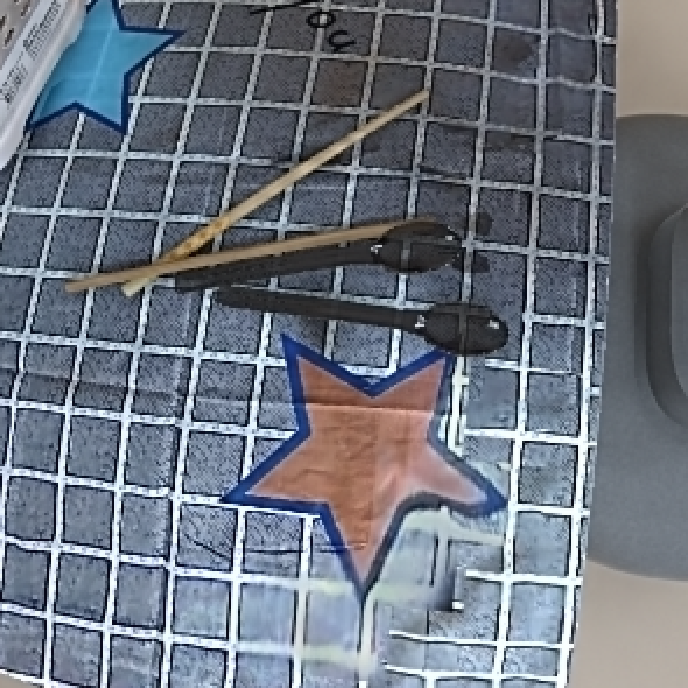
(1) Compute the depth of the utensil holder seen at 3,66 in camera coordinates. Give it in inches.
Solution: 18 in from the camera.
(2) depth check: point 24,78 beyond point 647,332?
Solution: no
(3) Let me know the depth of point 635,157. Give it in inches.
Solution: Around 31 in.
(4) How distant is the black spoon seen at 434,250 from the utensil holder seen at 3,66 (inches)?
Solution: About 12 in.
